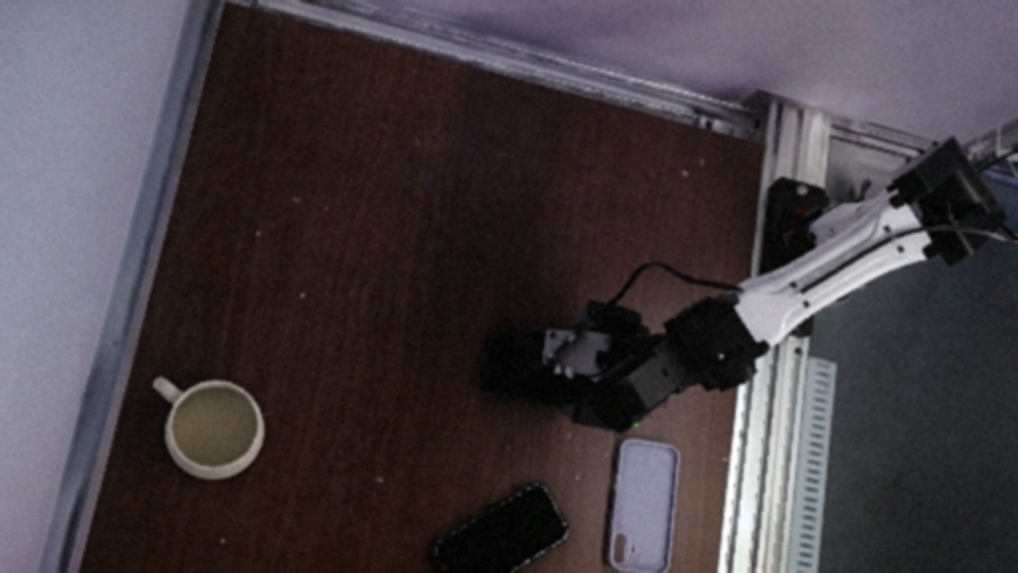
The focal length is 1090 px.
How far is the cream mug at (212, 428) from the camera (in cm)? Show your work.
Real size ≈ 9.7 cm
Edges: (165, 428), (264, 428)
Size in the image = 264 - 165 = 99 px
Distance = focal length · real size / size in the image = 1090 · 9.7 / 99 = 106.8 cm
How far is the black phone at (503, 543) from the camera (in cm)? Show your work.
Real size ≈ 6.9 cm
Edges: (485, 513), (517, 566)
Size in the image = √((517 - 485)² + (566 - 513)²) = 62 px
Distance = focal length · real size / size in the image = 1090 · 6.9 / 62 = 121.3 cm
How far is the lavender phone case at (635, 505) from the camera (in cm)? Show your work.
Real size ≈ 7.6 cm
Edges: (612, 503), (674, 509)
Size in the image = √((674 - 612)² + (509 - 503)²) = 62 px
Distance = focal length · real size / size in the image = 1090 · 7.6 / 62 = 133.6 cm
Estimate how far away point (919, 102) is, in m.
1.397
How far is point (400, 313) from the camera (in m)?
1.266
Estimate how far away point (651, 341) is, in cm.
111.7
